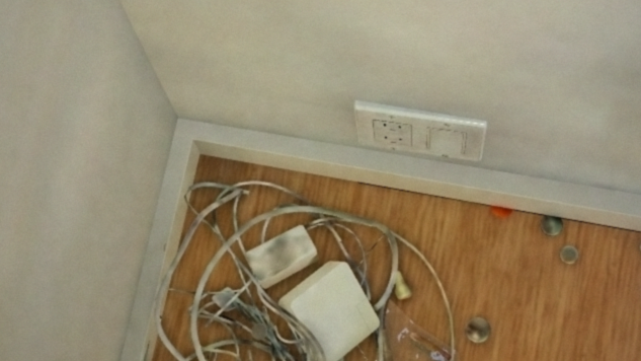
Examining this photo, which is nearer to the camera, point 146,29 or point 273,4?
point 273,4

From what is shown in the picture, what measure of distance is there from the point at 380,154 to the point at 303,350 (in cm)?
19.5

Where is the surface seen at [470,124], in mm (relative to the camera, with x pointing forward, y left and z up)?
(1192, -122, 46)

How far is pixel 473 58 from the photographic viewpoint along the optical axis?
41.28 inches

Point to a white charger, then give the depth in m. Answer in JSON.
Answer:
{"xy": [299, 254], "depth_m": 1.334}

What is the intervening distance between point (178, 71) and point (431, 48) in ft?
0.86

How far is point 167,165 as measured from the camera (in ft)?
4.44

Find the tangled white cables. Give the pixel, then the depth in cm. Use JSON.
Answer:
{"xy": [228, 304], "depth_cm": 134.1}

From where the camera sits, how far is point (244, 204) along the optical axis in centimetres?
139.6

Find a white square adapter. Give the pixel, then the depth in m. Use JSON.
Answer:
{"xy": [331, 291], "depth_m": 1.317}

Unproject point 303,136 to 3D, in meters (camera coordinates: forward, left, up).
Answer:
(1.344, 0.016, 0.040)

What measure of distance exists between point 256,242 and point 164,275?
9.6 centimetres

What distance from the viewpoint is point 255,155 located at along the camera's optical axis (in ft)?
4.50

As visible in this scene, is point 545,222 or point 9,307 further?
point 545,222

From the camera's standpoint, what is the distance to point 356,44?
3.497 ft

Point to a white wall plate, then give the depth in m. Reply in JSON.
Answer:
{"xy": [373, 127], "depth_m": 1.242}

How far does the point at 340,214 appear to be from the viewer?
1.32 metres

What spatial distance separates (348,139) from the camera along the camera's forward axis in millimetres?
1324

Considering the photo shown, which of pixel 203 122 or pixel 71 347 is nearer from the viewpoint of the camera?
pixel 71 347

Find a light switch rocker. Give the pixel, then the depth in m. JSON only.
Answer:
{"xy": [449, 145], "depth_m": 1.253}

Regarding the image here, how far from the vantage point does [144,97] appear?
3.970ft

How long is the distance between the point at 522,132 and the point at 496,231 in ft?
0.64
